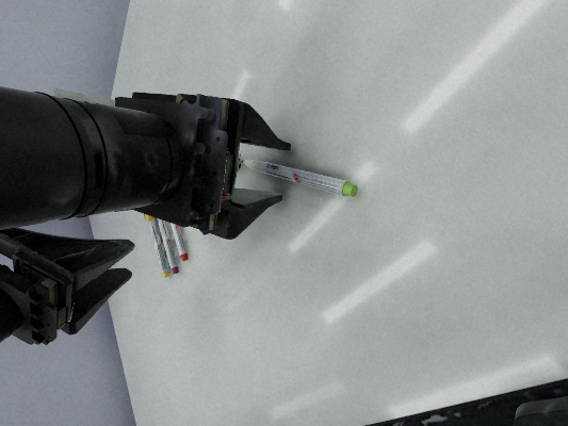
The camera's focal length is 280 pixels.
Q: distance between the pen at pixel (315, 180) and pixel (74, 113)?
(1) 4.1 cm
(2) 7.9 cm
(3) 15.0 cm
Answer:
(3) 15.0 cm
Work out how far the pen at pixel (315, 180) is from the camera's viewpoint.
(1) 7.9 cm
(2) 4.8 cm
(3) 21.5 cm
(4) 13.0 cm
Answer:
(3) 21.5 cm
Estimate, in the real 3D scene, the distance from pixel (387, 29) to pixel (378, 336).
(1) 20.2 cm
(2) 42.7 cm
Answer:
(1) 20.2 cm
